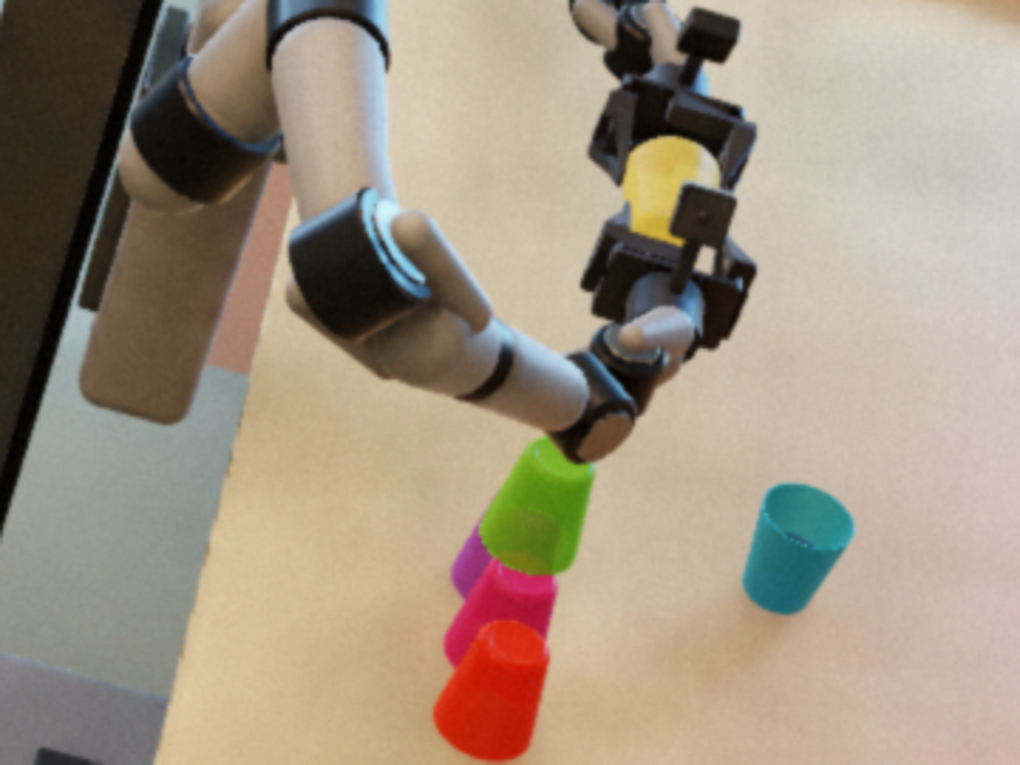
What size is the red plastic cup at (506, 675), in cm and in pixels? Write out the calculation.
Real size ≈ 10.4 cm
Edge pixels: (467, 754), (530, 629)
Size in pixels = √((530 − 467)² + (754 − 629)²) = 140 px
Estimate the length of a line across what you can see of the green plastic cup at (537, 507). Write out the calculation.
Real size ≈ 6.9 cm
Edge pixels: (502, 486), (580, 533)
Size in pixels = √((580 − 502)² + (533 − 486)²) = 91 px
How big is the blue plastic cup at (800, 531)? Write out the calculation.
Real size ≈ 10.6 cm
Edge pixels: (762, 609), (822, 490)
Size in pixels = √((822 − 762)² + (609 − 490)²) = 133 px
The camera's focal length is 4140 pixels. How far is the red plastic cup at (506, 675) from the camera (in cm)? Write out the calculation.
Depth = focal length × real size / size in pixels = 4140 × 10.4 / 140 = 307.5 cm
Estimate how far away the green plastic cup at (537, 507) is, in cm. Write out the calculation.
Depth = focal length × real size / size in pixels = 4140 × 6.9 / 91 = 313.9 cm
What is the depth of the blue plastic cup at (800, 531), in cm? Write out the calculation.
Depth = focal length × real size / size in pixels = 4140 × 10.6 / 133 = 330.0 cm
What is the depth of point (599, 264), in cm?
313.0
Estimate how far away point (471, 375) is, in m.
2.813
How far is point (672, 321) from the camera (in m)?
3.044
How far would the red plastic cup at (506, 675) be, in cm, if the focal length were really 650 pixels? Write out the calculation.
Depth = focal length × real size / size in pixels = 650 × 10.4 / 140 = 48.3 cm
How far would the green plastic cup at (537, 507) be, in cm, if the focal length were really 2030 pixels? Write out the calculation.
Depth = focal length × real size / size in pixels = 2030 × 6.9 / 91 = 153.9 cm
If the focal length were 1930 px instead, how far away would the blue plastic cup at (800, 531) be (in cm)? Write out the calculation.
Depth = focal length × real size / size in pixels = 1930 × 10.6 / 133 = 153.8 cm
